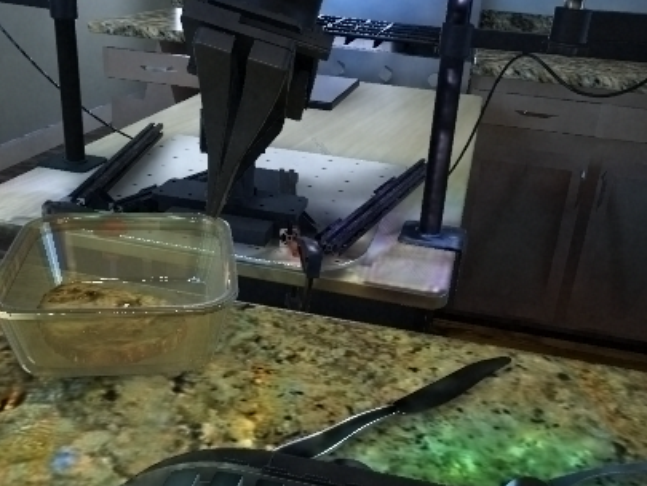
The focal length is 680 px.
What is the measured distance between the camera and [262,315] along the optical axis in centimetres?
55.2

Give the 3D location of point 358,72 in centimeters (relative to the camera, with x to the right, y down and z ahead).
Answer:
(10.2, -49.3, 196.0)

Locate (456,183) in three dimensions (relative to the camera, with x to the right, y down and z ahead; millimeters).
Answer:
(227, -102, 1158)

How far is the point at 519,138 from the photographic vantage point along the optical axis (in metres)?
1.98

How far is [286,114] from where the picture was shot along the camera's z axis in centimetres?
44.0

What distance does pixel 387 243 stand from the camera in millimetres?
906

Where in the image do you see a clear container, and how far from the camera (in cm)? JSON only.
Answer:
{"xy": [144, 256], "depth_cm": 57.4}

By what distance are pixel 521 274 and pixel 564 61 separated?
26.26 inches

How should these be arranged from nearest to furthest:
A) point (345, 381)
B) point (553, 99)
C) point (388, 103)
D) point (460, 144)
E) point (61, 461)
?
point (61, 461), point (345, 381), point (460, 144), point (388, 103), point (553, 99)

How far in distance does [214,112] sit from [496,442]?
26.6 cm

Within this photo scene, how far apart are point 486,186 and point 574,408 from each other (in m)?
1.65

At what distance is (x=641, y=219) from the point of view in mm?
1988

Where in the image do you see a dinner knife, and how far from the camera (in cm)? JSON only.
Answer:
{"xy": [310, 445], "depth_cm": 40.3}

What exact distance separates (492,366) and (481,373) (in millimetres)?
14

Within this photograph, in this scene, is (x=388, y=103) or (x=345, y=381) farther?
(x=388, y=103)

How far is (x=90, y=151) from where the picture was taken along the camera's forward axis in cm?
118.4

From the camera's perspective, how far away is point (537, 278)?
213.1 centimetres

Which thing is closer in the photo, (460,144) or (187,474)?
(187,474)

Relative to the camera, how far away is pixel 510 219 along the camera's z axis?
6.815 ft
